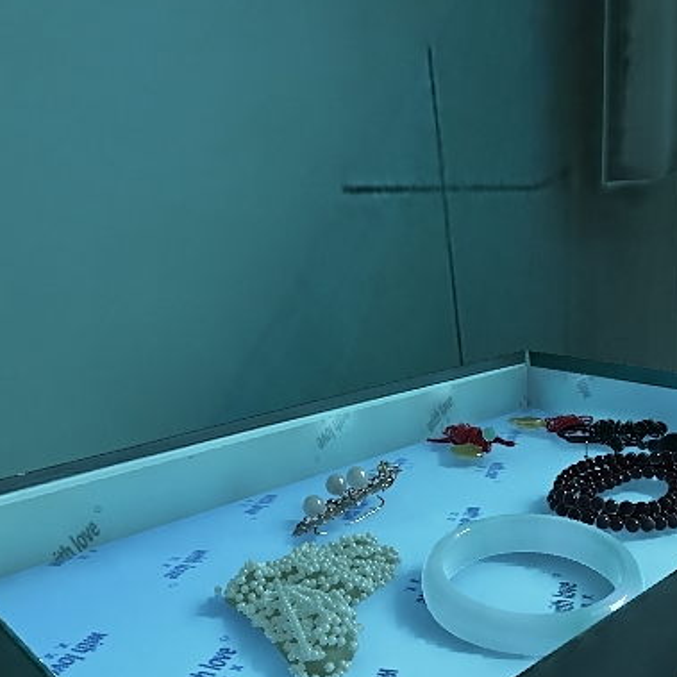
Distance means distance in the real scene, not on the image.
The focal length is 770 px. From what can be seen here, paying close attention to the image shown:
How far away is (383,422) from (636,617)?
237 mm

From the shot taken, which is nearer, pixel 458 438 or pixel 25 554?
pixel 25 554

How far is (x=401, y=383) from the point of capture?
40.9 cm

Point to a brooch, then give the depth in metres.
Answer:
(358, 476), 0.311 metres

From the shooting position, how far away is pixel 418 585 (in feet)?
0.841

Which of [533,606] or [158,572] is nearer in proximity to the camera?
[533,606]

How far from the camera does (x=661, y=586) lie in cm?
17.6

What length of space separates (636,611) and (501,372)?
0.965ft

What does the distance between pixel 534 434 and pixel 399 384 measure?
0.271 feet

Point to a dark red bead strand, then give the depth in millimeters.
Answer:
(672, 472), 320 millimeters

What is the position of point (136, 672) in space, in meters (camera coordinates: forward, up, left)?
(0.219, -0.095, 0.057)

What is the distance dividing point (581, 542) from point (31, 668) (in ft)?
0.576

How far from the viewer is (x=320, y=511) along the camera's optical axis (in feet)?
1.021

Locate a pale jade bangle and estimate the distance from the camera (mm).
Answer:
(517, 538), 270 mm

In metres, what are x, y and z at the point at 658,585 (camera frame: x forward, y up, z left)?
(0.176, -0.059, -0.077)

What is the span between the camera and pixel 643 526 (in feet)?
0.909

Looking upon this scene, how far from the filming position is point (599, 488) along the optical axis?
31.6 centimetres

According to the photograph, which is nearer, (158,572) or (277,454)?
(158,572)

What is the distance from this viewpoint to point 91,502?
30.8 cm

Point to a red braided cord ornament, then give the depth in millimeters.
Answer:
[467, 443], 384 millimeters

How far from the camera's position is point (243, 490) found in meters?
0.350
